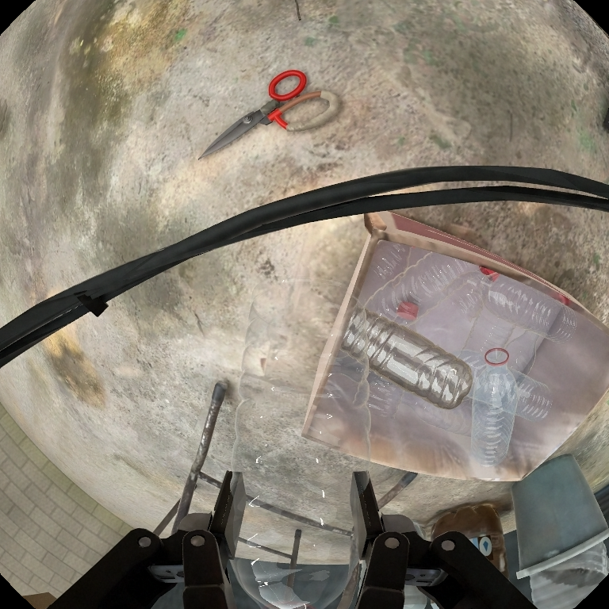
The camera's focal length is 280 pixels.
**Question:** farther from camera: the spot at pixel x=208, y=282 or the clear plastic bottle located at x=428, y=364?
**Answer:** the spot at pixel x=208, y=282

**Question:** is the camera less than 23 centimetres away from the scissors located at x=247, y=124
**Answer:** no

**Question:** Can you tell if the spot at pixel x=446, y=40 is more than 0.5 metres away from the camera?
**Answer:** no

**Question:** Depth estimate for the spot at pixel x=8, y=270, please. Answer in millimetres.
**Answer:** around 619 millimetres

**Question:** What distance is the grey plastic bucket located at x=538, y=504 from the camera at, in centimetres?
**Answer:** around 41.8 centimetres

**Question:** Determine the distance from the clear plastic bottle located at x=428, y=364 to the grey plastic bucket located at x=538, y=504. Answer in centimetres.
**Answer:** around 70.0 centimetres

